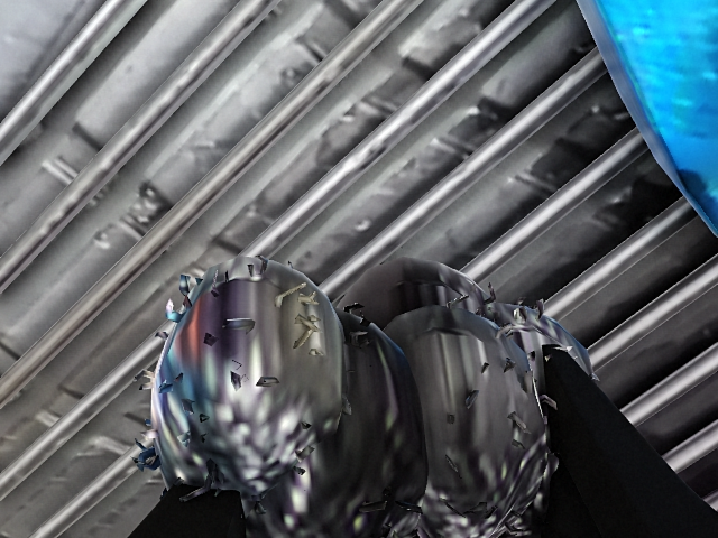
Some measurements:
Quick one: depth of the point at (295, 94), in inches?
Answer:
around 6.0 inches
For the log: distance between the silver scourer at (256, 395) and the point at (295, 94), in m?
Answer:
around 0.097 meters
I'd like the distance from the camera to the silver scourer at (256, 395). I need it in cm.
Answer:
around 6.9 centimeters
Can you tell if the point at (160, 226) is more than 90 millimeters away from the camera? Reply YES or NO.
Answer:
YES
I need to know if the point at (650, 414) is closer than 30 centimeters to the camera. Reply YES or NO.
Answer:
YES
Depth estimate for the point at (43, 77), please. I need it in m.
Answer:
around 0.151 meters
